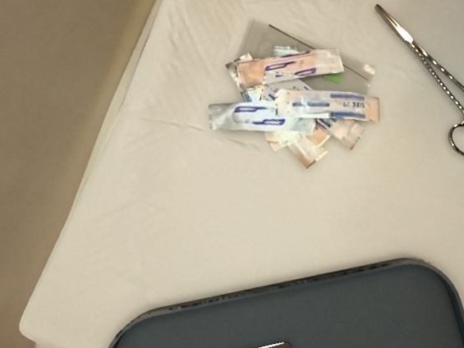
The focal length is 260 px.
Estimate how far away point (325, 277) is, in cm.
19.7
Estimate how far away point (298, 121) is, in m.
0.222
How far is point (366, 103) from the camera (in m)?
0.229
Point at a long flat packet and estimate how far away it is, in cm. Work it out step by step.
Location: (225, 113)
Edges: (208, 114), (316, 119)
Span in pixels = √((316 − 208)² + (119 − 114)²) = 108 px
Physical span ≈ 9.3 cm
Depth = focal length × physical span / span in pixels = 260 × 9.3 / 108 = 22.4 cm
